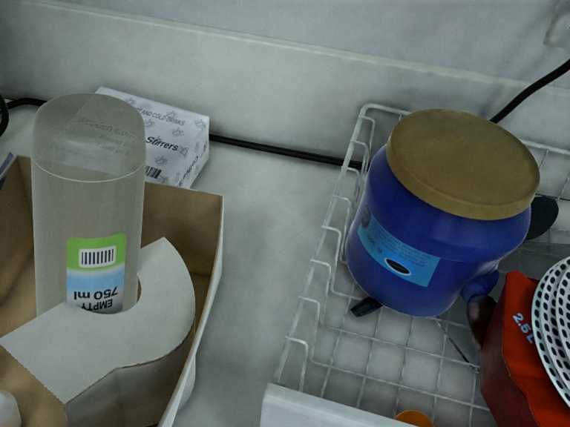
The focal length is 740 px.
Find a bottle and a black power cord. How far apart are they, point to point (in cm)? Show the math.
Bottle: pixel (98, 224), depth: about 57.7 cm
Black power cord: pixel (315, 158), depth: about 92.7 cm
Offset across the image: about 20.0 cm
Depth offset = 92.7 - 57.7 = 35.0 cm
Straight-line distance = sqrt(offset across the image^2 + depth offset^2) = sqrt(20.0^2 + 35.0^2) = 40.3 cm
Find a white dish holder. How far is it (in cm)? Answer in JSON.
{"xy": [280, 405], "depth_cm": 54.7}
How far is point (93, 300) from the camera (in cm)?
62.1
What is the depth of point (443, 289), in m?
0.730
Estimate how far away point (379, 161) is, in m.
0.734
